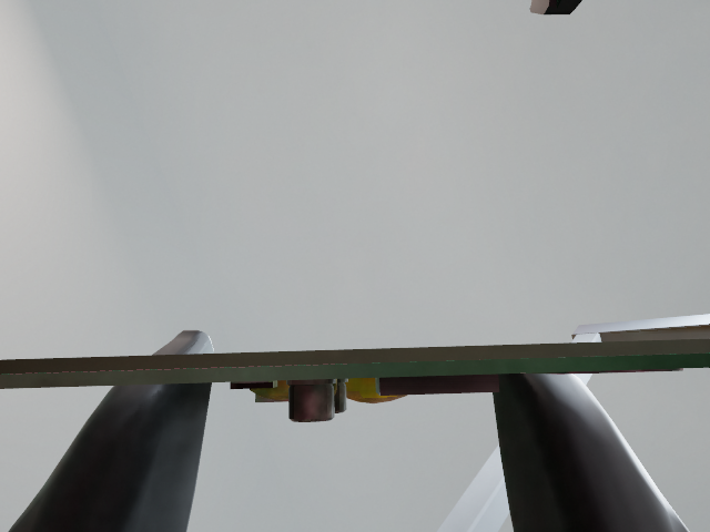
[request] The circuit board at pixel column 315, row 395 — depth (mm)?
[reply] Depth: 86mm.
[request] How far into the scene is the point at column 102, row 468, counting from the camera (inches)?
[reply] 2.8in or so.
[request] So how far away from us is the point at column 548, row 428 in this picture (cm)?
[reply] Looks like 7.6cm.
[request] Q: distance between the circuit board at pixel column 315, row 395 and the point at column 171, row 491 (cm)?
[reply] approx 2.3cm
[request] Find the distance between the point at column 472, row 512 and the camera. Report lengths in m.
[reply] It's 0.671m away.
